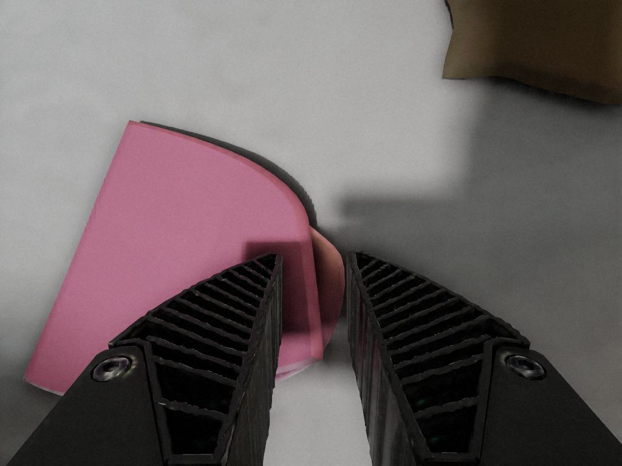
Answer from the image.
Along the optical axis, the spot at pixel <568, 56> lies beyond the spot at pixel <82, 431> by 0.069 m.
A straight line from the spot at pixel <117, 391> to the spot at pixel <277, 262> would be 0.047 m long.
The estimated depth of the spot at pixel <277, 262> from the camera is 0.088 m.
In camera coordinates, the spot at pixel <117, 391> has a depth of 0.047 m.
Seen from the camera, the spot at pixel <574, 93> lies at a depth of 0.113 m.
